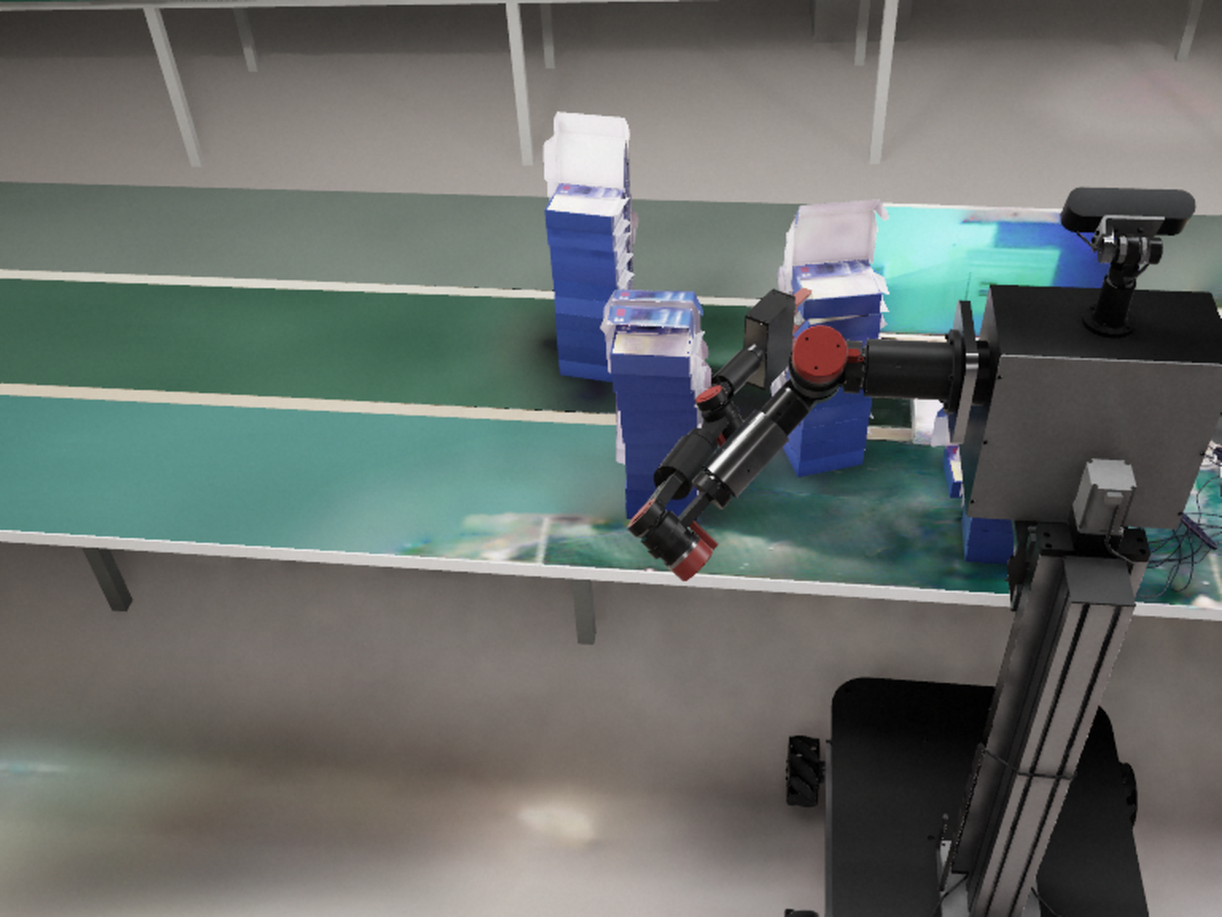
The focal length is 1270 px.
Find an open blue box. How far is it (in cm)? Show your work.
Position in the image: (828, 239)
Edges: (788, 250), (874, 243)
Size in pixels = √((874 - 788)² + (250 - 243)²) = 86 px
True size ≈ 15.1 cm
Depth = focal length · true size / size in pixels = 1270 · 15.1 / 86 = 223.0 cm
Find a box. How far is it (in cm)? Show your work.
Position in the image: (640, 422)
Edges: (620, 418), (696, 415)
Size in pixels = √((696 - 620)² + (418 - 415)²) = 76 px
True size ≈ 13.3 cm
Depth = focal length · true size / size in pixels = 1270 · 13.3 / 76 = 222.2 cm
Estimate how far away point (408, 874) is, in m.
2.680
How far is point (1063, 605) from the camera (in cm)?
166.9
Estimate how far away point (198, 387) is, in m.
2.758
